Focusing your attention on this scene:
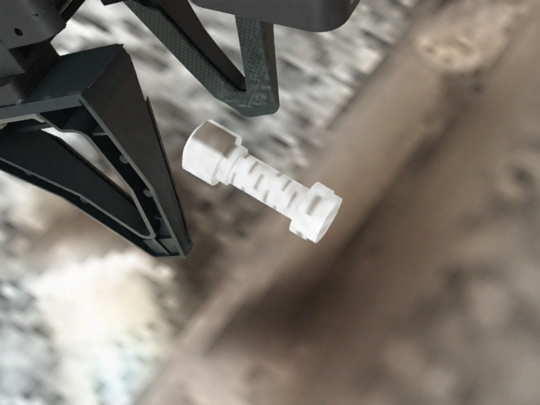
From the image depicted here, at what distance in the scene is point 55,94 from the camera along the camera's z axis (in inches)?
11.08

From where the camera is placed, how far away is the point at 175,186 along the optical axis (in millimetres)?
326

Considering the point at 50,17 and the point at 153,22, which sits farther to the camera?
the point at 153,22

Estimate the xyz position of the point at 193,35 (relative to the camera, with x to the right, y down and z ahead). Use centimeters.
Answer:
(-2.5, -5.5, 37.6)

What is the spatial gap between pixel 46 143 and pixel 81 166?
0.01 m

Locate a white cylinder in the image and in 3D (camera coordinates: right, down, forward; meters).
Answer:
(313, 204), at (0.014, 0.001, 0.370)

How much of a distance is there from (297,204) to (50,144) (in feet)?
0.28

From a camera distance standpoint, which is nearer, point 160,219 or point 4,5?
point 4,5

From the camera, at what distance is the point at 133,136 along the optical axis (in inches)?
11.75

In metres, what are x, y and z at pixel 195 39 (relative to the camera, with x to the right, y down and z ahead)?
(-0.024, -0.053, 0.377)

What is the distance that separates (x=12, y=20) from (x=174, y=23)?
107 mm

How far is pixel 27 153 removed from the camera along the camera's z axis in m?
0.33

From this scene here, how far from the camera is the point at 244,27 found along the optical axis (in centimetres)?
36.0

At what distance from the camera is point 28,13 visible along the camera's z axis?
0.27 meters

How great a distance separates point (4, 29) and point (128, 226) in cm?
8.1

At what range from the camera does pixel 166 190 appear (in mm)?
322

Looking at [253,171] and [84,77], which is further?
[253,171]

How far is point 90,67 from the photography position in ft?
0.93
